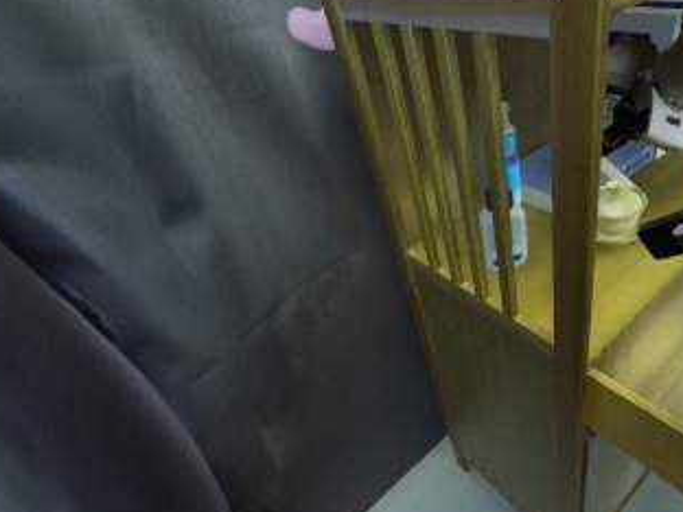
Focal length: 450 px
How far into the scene is point x=487, y=235, counting from the camera?
From the lens, point x=487, y=235 is about 58.5 cm away.
Depth estimate for point x=614, y=213, please.
From the lens, point x=614, y=213 is about 53.8 cm away.
Camera-wise, point x=620, y=460 or point x=635, y=77, which is closer?
Comparing how far point x=620, y=460 and point x=635, y=77 are from the camera, the nearer is point x=635, y=77.
Give the range difference of point x=629, y=195 relative to point x=668, y=68.
Point x=629, y=195 sits deeper in the scene than point x=668, y=68, by 9.7 cm.
If I'm looking through this camera, how far away is point x=489, y=228?
From the lens, point x=489, y=228 is about 57.7 cm away.
